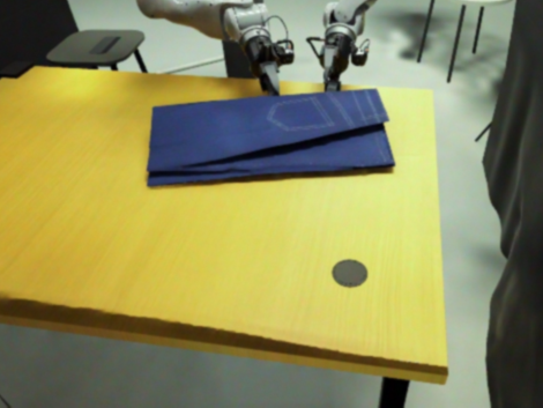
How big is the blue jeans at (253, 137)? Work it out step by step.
Actual span ≈ 50.7 cm
Opposite edges: (149, 146), (384, 126)
Span in the image = √((384 − 149)² + (146 − 126)²) = 236 px
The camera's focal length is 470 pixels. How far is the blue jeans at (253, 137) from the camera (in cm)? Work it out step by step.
Depth = focal length × actual span / span in the image = 470 × 50.7 / 236 = 101.0 cm
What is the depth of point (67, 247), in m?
0.82
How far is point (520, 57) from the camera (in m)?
1.72
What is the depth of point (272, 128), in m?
0.99
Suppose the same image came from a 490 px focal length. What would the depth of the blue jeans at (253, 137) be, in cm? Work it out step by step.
Depth = focal length × actual span / span in the image = 490 × 50.7 / 236 = 105.3 cm
